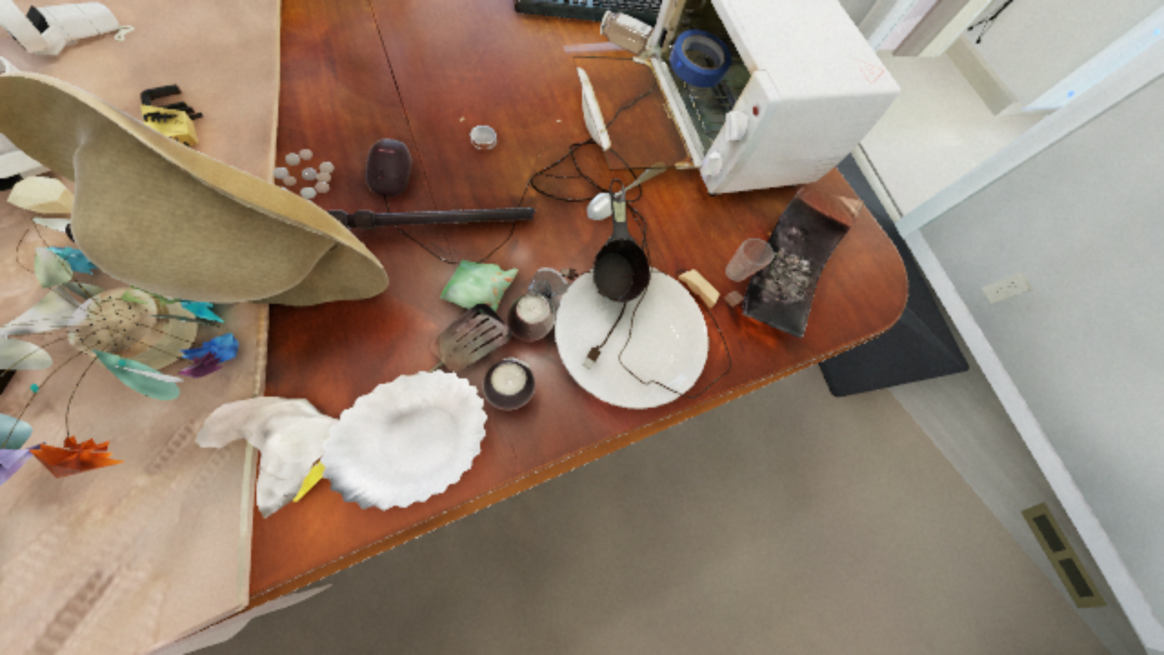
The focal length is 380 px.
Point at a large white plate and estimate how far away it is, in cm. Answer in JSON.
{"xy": [675, 357], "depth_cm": 56.0}
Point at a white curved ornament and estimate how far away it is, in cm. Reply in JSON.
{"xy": [286, 444], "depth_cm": 39.6}
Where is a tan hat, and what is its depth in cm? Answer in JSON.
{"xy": [242, 237], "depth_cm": 38.7}
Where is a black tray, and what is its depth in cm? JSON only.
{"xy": [781, 279], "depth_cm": 63.9}
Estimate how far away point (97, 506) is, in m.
0.407
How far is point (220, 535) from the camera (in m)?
0.413
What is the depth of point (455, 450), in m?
0.474
